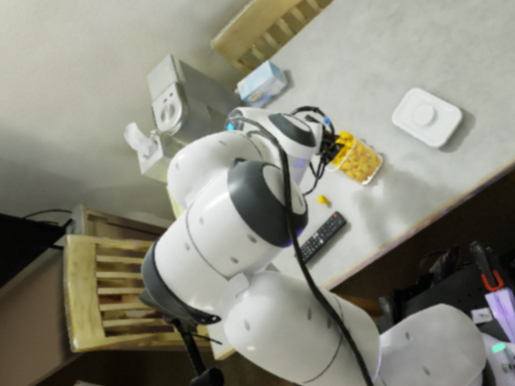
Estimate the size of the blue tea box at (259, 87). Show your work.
True span: about 15.1 cm
Endpoints: (243, 100), (281, 70)
Span in the image = sqrt((281 - 243)^2 + (100 - 70)^2) = 48 px
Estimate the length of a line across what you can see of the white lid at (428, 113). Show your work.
True span: about 10.5 cm
Endpoints: (415, 136), (438, 98)
Span in the image = sqrt((438 - 415)^2 + (136 - 98)^2) = 44 px
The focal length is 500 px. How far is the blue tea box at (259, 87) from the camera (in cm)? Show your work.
Distance = focal length * true span / span in the image = 500 * 15.1 / 48 = 157.3 cm
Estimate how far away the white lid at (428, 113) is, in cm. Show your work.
Distance = focal length * true span / span in the image = 500 * 10.5 / 44 = 119.3 cm
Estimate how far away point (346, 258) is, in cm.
121.6
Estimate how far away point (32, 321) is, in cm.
205.2
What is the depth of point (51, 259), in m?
2.118
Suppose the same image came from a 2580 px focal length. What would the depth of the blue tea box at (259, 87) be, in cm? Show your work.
Distance = focal length * true span / span in the image = 2580 * 15.1 / 48 = 811.6 cm
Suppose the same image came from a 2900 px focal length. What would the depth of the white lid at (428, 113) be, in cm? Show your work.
Distance = focal length * true span / span in the image = 2900 * 10.5 / 44 = 692.0 cm
